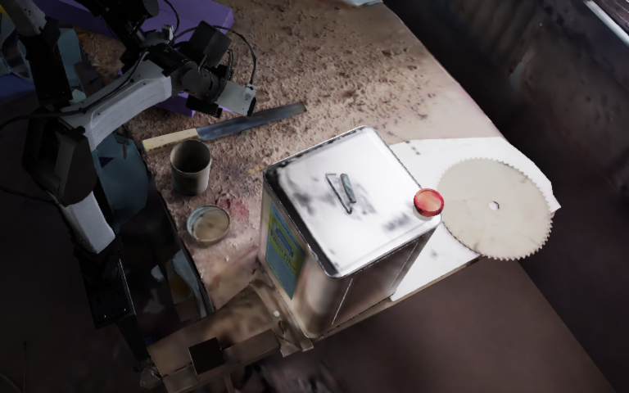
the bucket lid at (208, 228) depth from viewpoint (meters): 1.23
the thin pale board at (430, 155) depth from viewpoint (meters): 1.43
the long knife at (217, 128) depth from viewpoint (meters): 1.39
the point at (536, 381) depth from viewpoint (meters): 2.09
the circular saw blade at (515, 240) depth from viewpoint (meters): 1.32
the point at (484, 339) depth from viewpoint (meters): 2.16
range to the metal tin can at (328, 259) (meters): 0.87
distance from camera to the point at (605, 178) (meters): 1.79
